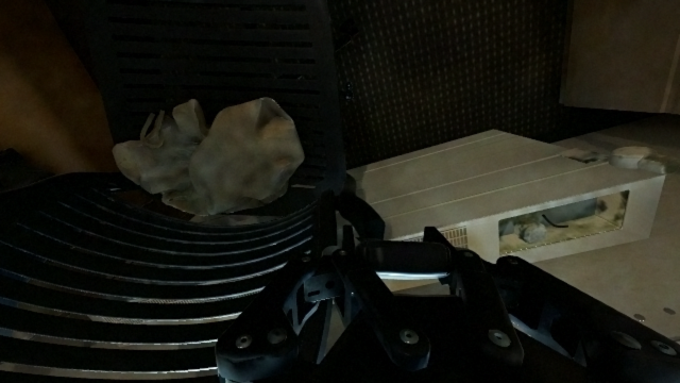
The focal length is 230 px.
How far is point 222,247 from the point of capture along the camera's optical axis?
0.371m

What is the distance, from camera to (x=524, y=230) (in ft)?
1.386

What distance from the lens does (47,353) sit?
0.245m

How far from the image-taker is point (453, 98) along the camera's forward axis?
2.807 ft

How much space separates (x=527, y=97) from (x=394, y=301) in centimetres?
108.6

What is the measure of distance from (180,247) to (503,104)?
1.066 meters

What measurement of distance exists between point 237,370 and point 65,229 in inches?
17.66

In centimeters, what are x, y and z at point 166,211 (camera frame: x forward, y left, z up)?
(73.3, 54.4, -6.2)

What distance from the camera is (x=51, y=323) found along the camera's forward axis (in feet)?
0.861

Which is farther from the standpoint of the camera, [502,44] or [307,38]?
[502,44]

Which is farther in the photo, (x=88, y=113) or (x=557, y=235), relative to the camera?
(x=88, y=113)

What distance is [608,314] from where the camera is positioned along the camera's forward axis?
81 mm

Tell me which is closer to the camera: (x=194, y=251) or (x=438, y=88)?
(x=194, y=251)

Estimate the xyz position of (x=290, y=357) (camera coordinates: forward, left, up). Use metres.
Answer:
(0.069, 0.015, -0.049)

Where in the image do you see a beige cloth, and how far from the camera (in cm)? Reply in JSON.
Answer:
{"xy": [224, 168], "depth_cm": 42.8}

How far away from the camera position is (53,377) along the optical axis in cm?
23.5

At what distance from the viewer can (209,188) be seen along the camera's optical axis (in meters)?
0.437

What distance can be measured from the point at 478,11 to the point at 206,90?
854 mm

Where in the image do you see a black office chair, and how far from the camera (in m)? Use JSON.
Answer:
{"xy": [245, 78], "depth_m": 0.455}
